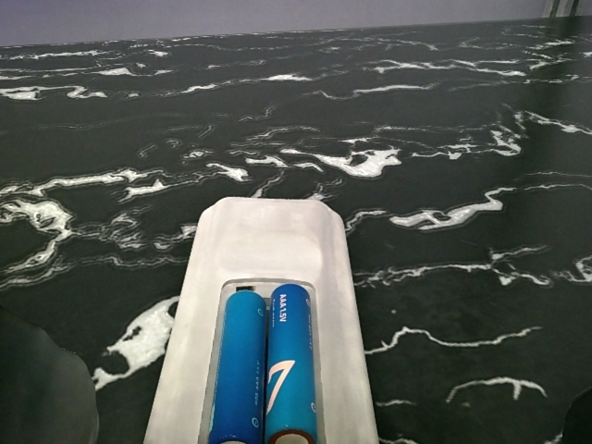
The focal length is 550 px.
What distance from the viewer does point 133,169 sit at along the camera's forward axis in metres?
0.24

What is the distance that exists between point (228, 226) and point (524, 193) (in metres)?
0.14

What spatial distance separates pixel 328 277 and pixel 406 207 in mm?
84

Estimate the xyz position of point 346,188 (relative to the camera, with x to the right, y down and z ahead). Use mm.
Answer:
(22, -15, 238)

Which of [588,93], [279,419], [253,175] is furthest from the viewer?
[588,93]

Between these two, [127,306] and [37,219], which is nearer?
[127,306]

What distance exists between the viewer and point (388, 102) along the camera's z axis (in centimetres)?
33.0

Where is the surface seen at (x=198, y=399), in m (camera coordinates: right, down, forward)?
(-0.020, 0.037, 0.114)

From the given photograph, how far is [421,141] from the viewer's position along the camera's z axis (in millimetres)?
284

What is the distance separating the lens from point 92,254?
0.19 metres

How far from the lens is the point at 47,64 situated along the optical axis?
1.185 ft

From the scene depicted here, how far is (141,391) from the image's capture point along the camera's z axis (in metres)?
0.14

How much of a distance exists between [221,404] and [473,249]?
0.417 ft

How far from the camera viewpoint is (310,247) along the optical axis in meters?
0.16

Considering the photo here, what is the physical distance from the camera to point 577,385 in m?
0.15

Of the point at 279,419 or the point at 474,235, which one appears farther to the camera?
the point at 474,235

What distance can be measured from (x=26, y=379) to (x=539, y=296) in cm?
16.4

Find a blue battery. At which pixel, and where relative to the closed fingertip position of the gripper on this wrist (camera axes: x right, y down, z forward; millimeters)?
[247, 324], offset (-19, -5, 25)
